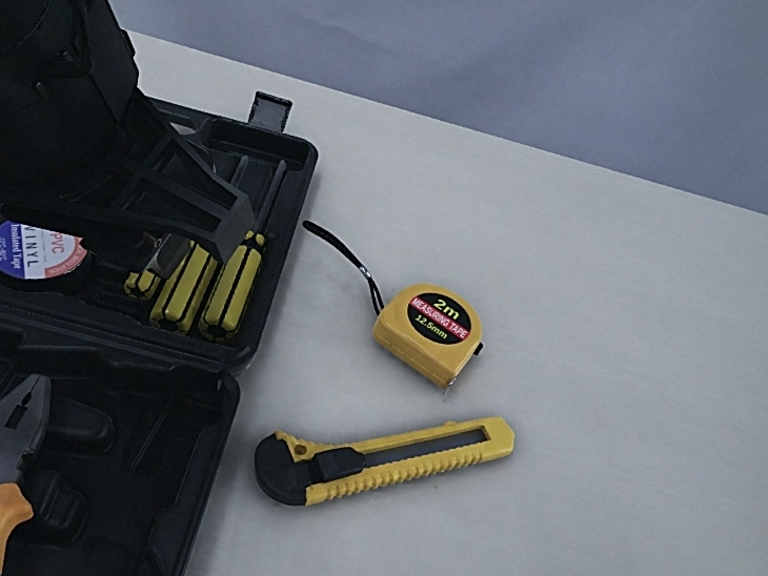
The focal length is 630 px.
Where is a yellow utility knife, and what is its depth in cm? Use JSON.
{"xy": [405, 457], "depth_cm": 33.2}
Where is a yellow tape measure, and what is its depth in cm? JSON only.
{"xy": [431, 346], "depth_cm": 36.5}
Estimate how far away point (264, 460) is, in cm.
31.2
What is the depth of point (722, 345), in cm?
44.7
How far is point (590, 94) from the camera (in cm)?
78.0
